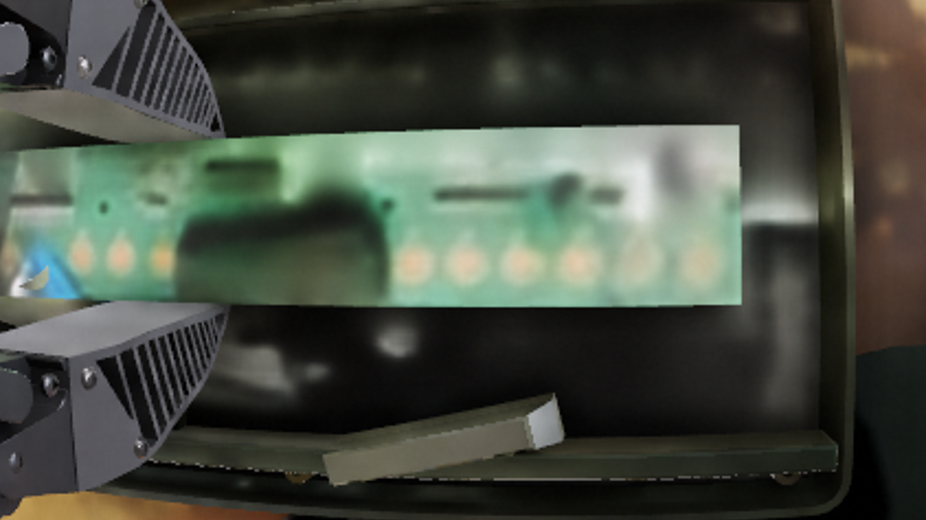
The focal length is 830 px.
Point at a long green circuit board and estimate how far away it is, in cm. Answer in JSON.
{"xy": [584, 242], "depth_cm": 16.2}
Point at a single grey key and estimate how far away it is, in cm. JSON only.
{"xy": [521, 424], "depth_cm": 16.4}
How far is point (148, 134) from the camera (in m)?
0.161
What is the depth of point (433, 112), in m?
0.181
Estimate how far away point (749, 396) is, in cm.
17.5
